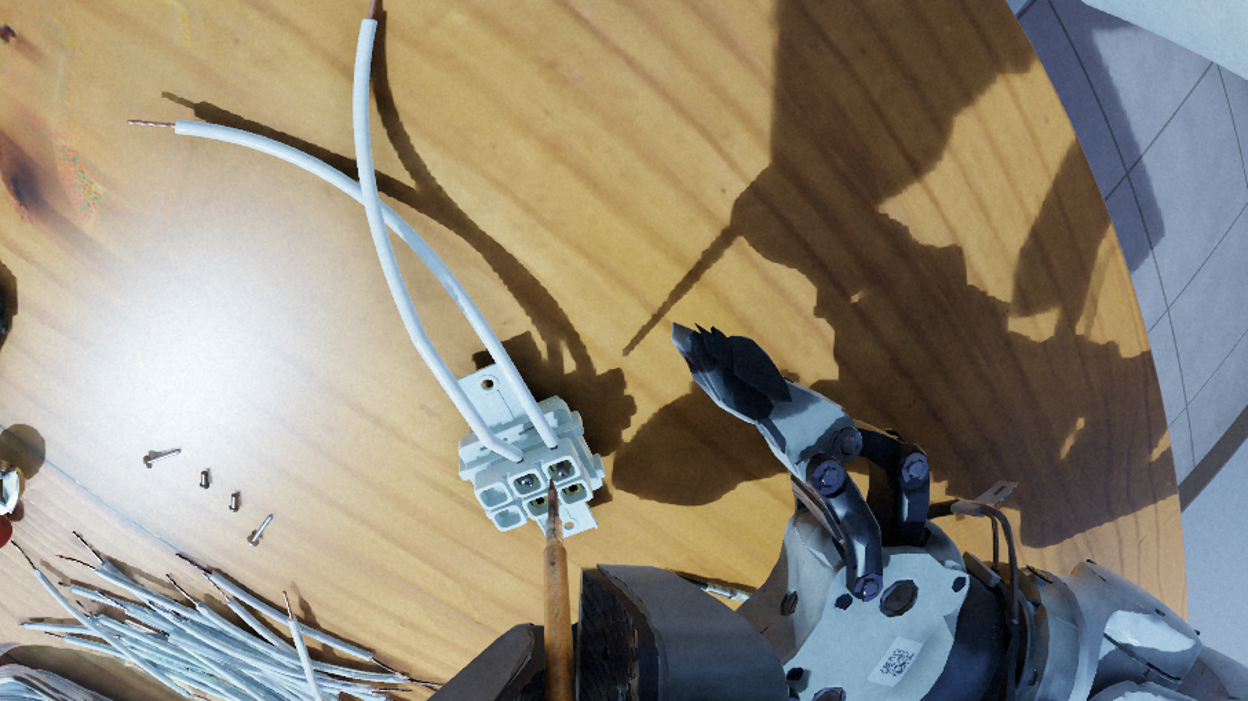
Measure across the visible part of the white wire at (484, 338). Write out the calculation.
Physical size ≈ 8.8 cm
Edges: (387, 205), (559, 440)
Apparent size = sqrt((559 - 387)^2 + (440 - 205)^2) = 291 px
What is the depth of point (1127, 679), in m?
0.16
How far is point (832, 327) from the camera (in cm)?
21.4
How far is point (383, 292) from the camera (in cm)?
19.9
